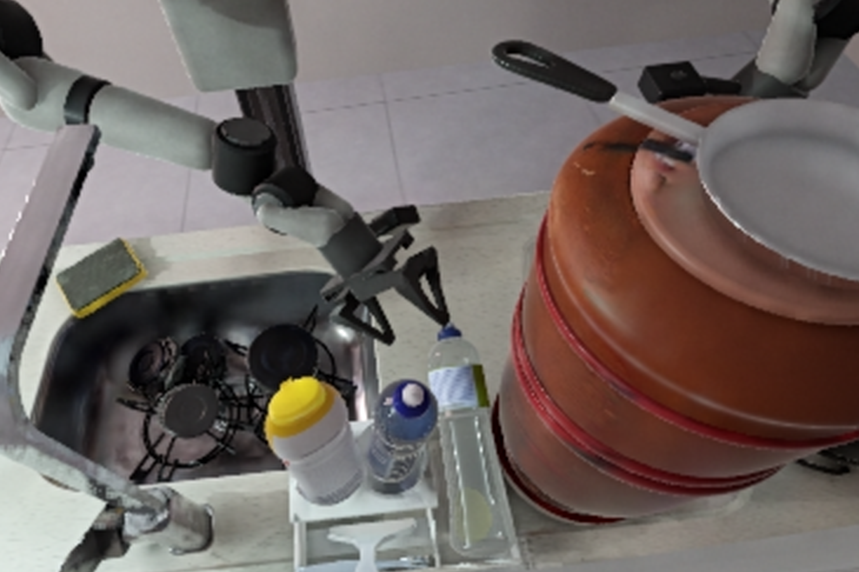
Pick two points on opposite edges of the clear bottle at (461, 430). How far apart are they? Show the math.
Real span ~ 21.2 cm
Endpoints: (444, 339), (486, 554)
Span in pixels = sqrt((486 - 444)**2 + (554 - 339)**2) = 219 px
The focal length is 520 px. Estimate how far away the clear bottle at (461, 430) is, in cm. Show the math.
Depth = focal length * real span / span in pixels = 520 * 21.2 / 219 = 50.3 cm
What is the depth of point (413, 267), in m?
0.498
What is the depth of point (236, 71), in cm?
79.2
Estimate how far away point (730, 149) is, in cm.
27.4
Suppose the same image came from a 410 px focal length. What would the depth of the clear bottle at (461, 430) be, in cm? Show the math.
Depth = focal length * real span / span in pixels = 410 * 21.2 / 219 = 39.7 cm
